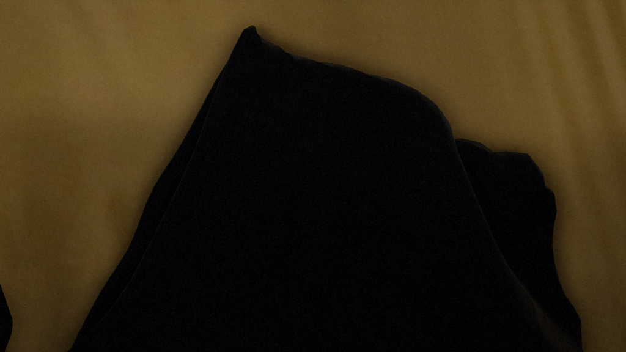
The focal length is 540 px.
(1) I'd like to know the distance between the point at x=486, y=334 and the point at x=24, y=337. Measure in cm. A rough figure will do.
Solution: 8 cm
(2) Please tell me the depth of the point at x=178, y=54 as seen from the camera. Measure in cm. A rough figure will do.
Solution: 11 cm
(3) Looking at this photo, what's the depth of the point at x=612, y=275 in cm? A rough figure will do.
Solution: 10 cm
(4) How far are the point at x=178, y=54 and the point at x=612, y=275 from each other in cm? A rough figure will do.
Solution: 9 cm
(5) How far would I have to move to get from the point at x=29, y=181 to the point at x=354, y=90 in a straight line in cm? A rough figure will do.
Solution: 7 cm
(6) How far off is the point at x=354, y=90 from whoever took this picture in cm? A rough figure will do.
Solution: 9 cm
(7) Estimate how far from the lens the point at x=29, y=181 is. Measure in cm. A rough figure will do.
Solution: 11 cm
